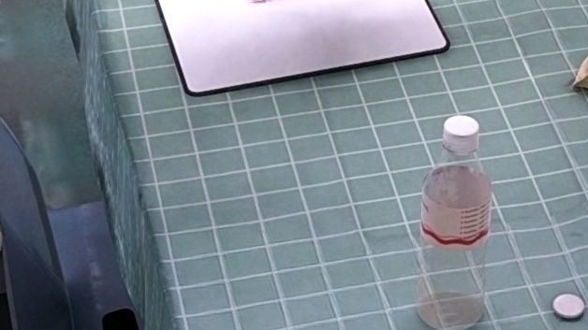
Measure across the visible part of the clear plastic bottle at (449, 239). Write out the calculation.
Physical size ≈ 6.2 cm
Endpoints: (420, 238), (487, 242)
Apparent size = √((487 - 420)² + (242 - 238)²) = 67 px
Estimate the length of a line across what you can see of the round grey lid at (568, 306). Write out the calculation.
Physical size ≈ 3.0 cm
Endpoints: (552, 306), (584, 306)
Apparent size = 584 - 552 = 32 px
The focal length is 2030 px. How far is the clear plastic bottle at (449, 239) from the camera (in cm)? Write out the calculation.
Depth = focal length · physical size / apparent size = 2030 · 6.2 / 67 = 187.9 cm
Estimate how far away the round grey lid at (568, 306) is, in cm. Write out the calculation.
Depth = focal length · physical size / apparent size = 2030 · 3.0 / 32 = 190.3 cm
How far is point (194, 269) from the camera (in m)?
1.972
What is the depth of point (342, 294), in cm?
194.2
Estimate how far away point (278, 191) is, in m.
2.065
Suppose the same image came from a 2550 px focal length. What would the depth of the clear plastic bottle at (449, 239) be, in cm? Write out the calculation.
Depth = focal length · physical size / apparent size = 2550 · 6.2 / 67 = 236.0 cm
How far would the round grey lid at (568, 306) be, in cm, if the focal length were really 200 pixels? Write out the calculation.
Depth = focal length · physical size / apparent size = 200 · 3.0 / 32 = 18.8 cm
